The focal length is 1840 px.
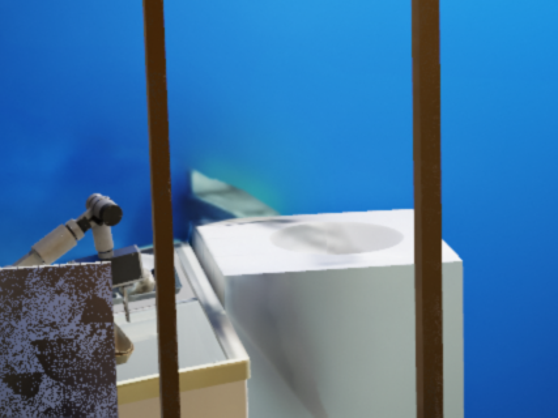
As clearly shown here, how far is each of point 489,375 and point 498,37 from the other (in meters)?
1.029

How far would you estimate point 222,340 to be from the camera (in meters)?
4.382

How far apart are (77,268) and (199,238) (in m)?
1.917

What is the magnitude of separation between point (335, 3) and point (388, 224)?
65.1 cm

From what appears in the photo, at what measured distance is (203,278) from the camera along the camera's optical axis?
4.936m

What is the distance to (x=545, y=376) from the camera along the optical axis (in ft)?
18.411

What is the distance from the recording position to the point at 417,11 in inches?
129.43

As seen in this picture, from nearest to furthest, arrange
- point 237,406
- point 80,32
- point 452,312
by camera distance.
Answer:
point 237,406, point 452,312, point 80,32

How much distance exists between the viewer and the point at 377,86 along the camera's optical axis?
5347 millimetres

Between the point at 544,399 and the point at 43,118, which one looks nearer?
the point at 43,118

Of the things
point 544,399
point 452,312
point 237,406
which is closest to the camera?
point 237,406

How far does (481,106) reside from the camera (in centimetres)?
540.5

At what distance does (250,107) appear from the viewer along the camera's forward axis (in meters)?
5.305

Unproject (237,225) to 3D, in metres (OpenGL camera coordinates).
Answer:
(-0.120, -0.047, -5.282)

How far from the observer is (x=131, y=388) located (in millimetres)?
4183

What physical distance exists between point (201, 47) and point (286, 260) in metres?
0.739

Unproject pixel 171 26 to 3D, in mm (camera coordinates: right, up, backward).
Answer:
(-304, 517, -5223)

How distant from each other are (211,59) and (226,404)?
1348 millimetres

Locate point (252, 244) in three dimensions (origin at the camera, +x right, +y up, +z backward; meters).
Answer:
(-0.072, -0.099, -5.056)

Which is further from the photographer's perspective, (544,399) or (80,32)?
(544,399)

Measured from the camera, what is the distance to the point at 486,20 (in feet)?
17.563

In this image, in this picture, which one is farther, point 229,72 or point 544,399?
point 544,399

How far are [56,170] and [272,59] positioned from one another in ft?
2.279
